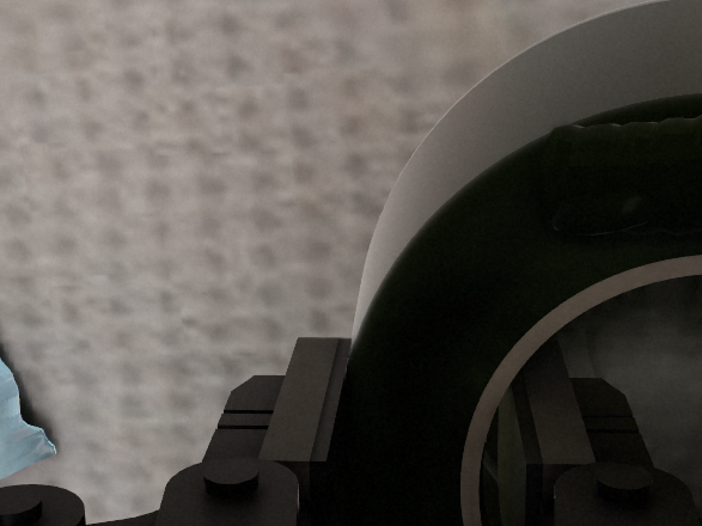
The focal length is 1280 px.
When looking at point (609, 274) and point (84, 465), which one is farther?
point (84, 465)

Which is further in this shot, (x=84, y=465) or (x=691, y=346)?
(x=84, y=465)

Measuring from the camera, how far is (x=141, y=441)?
0.972ft

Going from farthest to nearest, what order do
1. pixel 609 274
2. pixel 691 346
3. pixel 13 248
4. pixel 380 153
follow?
pixel 13 248, pixel 380 153, pixel 691 346, pixel 609 274

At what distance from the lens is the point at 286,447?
12.6cm

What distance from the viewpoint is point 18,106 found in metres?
0.276

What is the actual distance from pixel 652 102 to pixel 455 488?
1.86 inches

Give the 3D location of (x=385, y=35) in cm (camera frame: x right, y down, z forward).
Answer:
(0.7, -4.6, 25.6)

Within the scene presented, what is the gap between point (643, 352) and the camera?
0.609ft

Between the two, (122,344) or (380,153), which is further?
(122,344)

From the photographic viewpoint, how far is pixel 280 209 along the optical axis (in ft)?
0.892

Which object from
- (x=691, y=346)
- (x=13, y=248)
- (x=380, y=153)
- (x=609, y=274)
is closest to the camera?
(x=609, y=274)

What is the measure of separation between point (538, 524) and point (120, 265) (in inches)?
6.93

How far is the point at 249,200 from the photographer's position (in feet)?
0.895

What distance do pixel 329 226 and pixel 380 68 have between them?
3.6 cm

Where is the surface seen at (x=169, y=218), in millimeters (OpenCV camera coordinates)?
(-39, -10, 278)

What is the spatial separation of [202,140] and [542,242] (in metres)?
0.150

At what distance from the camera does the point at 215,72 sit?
0.265m

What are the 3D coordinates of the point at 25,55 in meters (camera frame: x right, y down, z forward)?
(-0.070, -0.044, 0.272)

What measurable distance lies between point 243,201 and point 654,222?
0.524 feet

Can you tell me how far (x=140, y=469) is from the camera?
0.299 meters

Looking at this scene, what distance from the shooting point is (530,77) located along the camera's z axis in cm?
15.4
